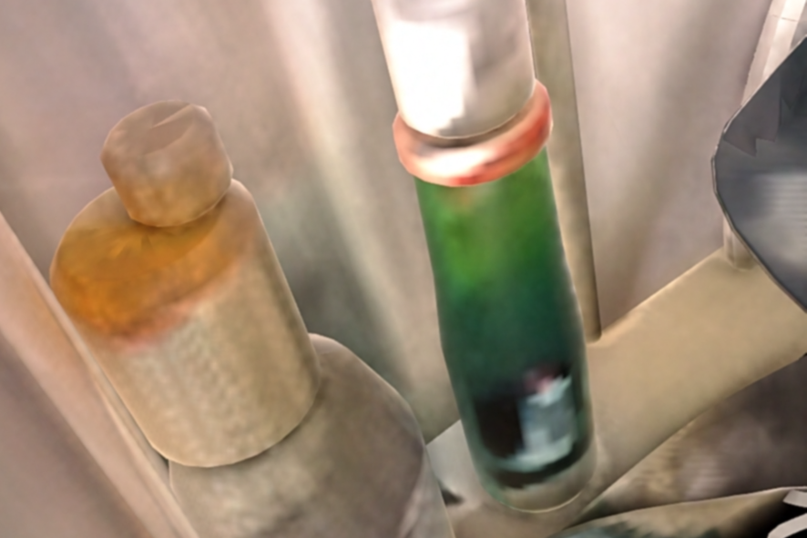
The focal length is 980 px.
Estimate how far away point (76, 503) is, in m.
0.11
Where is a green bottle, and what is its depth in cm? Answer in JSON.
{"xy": [477, 215], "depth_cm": 26.1}
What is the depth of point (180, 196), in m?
0.22
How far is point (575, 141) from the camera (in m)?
0.33
